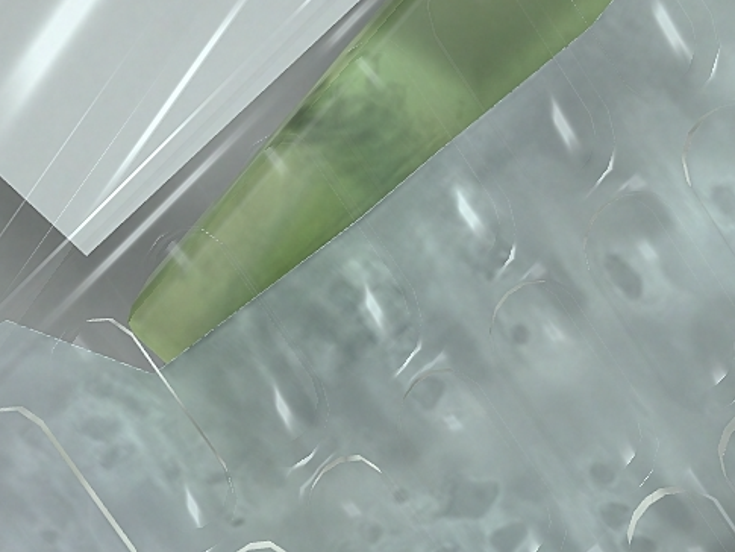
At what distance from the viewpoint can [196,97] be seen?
262mm

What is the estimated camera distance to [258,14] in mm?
257

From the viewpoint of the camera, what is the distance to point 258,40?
0.259 m

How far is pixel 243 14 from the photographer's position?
0.257 meters

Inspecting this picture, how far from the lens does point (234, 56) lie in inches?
10.23

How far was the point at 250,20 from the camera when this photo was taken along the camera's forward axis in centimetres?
25.8

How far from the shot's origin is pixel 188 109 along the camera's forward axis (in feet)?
0.863

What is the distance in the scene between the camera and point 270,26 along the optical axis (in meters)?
0.258
